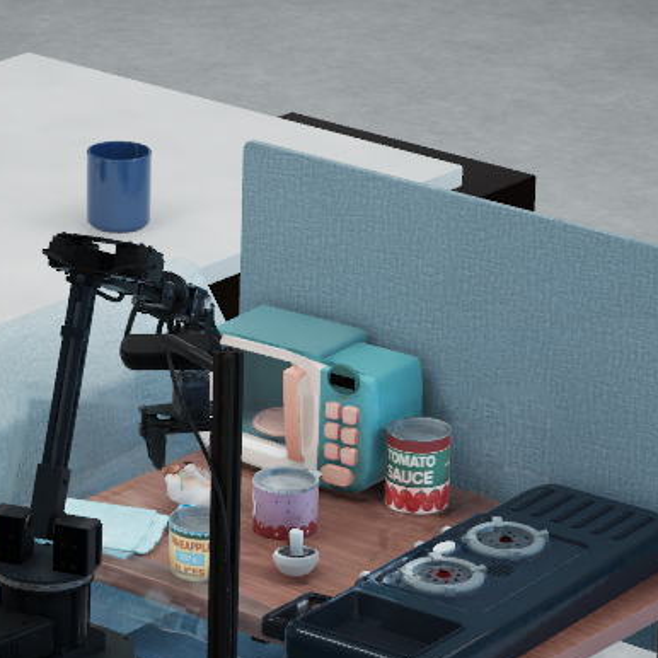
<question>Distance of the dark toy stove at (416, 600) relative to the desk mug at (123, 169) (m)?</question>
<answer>The direct distance between the desk mug at (123, 169) and the dark toy stove at (416, 600) works out to 1.26 metres.</answer>
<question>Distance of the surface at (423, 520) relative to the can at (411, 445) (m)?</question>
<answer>The direct distance between the can at (411, 445) and the surface at (423, 520) works out to 0.08 metres.</answer>
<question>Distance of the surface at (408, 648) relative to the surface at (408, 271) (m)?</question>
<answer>The direct distance between the surface at (408, 271) and the surface at (408, 648) works out to 0.53 metres.</answer>
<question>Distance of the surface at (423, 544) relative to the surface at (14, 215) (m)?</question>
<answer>The direct distance between the surface at (14, 215) and the surface at (423, 544) works out to 1.24 metres.</answer>
